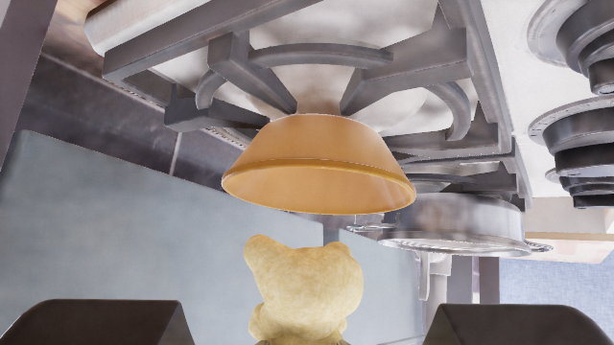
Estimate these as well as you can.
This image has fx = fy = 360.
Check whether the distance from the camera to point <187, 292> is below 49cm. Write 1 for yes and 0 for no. 1
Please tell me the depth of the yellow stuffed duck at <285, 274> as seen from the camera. Estimated at 12.8cm.
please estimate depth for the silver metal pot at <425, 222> It's roughly 21.7cm from the lens.
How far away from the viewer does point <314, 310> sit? 12.6cm or so.
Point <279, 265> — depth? About 13.0cm from the camera.
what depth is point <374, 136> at Around 13.7cm.
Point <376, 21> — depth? It's about 11.3cm away.
